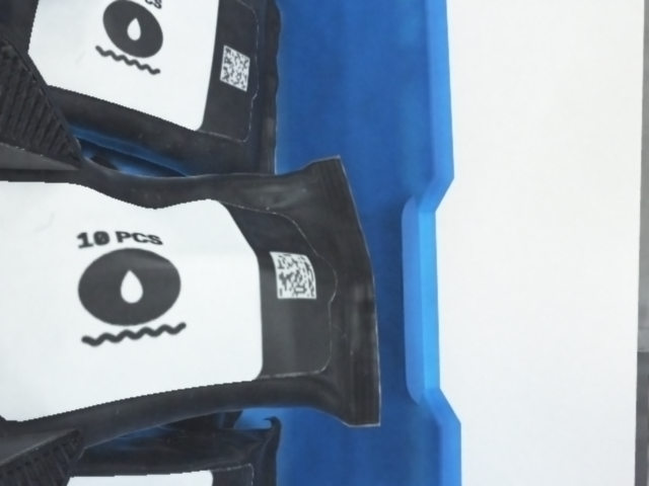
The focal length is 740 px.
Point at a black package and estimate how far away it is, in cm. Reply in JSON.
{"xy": [112, 266], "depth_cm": 17.4}
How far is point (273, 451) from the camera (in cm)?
29.3
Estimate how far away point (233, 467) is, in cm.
26.3
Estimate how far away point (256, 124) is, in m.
0.293
